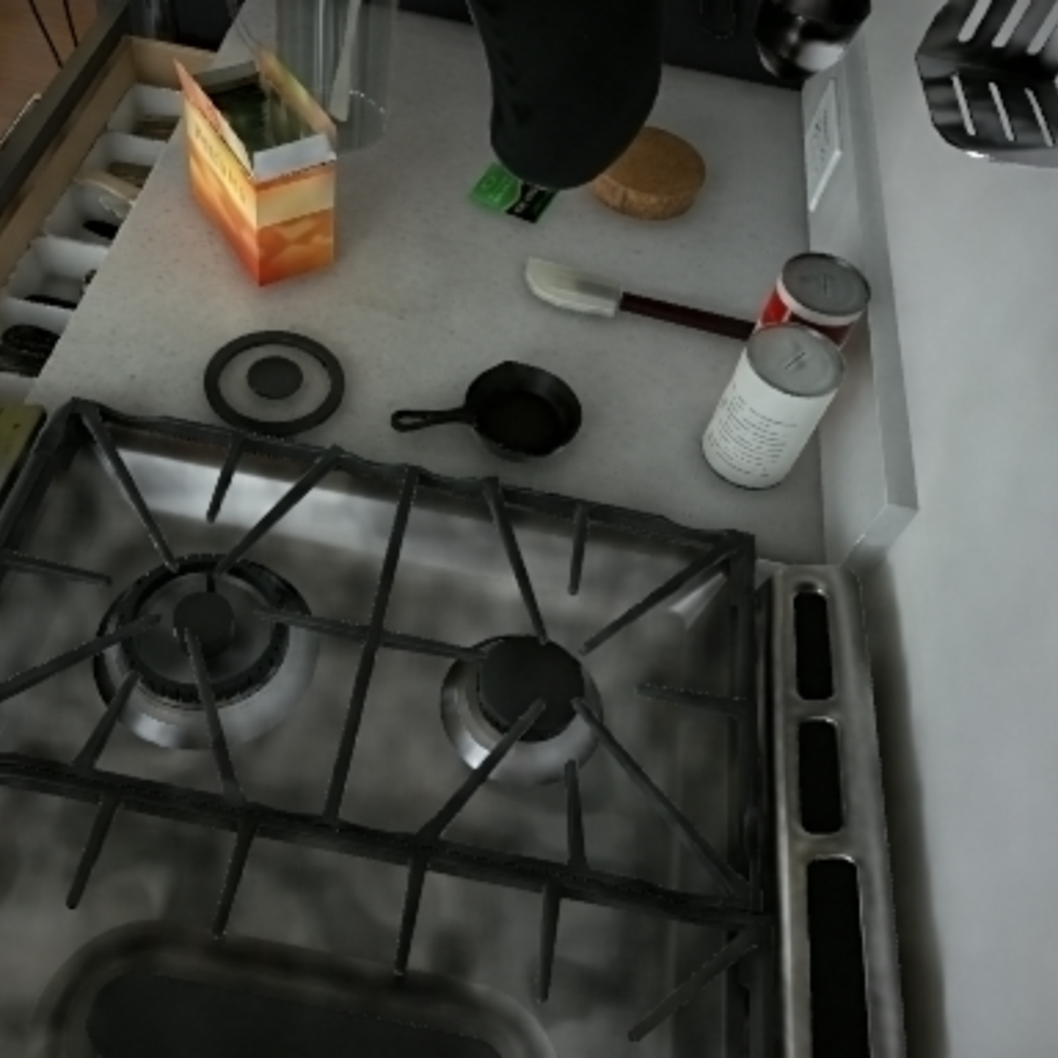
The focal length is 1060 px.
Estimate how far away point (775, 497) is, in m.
0.845
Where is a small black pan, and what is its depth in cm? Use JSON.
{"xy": [527, 420], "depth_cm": 85.7}
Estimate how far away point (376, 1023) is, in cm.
58.2
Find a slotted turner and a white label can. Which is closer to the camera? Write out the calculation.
Slotted turner: pixel (932, 56), depth ≈ 47.8 cm
White label can: pixel (753, 444), depth ≈ 80.7 cm
Depths: 47.8 < 80.7
Answer: slotted turner
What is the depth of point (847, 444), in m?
0.818
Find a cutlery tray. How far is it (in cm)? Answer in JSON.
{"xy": [122, 141], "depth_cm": 120.0}
